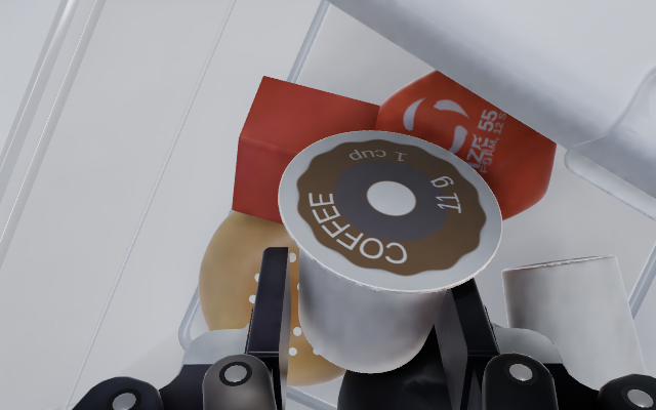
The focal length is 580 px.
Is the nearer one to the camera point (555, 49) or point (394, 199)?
point (555, 49)

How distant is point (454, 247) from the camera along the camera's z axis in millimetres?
121

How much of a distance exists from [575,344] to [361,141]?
0.304 feet

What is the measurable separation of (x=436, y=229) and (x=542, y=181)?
5.9 centimetres

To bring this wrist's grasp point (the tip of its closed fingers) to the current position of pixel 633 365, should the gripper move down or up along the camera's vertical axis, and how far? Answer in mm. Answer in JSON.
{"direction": "down", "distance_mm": 30}

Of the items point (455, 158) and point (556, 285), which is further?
point (556, 285)

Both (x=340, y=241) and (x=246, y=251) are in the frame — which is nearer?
(x=340, y=241)

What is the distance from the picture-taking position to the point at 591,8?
80 millimetres

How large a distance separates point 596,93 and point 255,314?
7.5 centimetres

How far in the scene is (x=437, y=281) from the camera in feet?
0.374

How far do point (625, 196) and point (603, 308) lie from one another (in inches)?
3.70

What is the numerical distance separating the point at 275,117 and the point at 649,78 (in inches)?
4.31

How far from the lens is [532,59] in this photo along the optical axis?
0.080 m

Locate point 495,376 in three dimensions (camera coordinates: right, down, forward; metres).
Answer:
(0.029, 0.030, 0.101)

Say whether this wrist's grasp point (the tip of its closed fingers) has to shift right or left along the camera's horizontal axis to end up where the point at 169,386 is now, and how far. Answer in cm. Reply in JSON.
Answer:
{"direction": "left", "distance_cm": 3.8}

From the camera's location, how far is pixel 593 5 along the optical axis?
80 mm

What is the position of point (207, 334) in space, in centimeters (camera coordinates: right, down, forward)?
(-2.5, 2.6, 11.7)

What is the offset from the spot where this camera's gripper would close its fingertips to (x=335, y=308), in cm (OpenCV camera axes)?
(-0.7, 0.5, -1.7)

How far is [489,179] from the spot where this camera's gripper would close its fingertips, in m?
0.045

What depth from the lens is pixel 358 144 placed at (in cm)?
14.3

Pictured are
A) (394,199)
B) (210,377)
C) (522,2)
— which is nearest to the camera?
(522,2)

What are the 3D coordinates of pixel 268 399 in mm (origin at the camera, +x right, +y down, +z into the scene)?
(-10, 33, 97)

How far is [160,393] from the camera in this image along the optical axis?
0.343 feet

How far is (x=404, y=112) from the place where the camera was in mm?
163

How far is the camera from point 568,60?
80 millimetres

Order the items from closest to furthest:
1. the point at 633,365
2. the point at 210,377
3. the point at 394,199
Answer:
the point at 210,377, the point at 394,199, the point at 633,365
